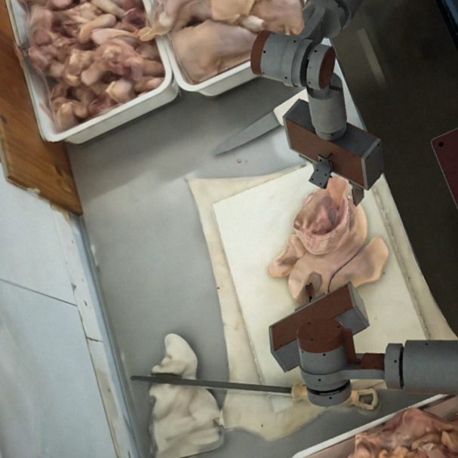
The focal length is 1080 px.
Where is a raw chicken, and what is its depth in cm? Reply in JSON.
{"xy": [356, 272], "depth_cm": 176.8}
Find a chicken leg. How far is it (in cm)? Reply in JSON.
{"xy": [195, 35], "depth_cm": 189.1}
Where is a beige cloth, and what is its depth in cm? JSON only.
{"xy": [229, 305], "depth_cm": 185.6}
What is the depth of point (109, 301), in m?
1.936
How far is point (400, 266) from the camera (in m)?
1.772
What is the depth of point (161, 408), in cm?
180.6
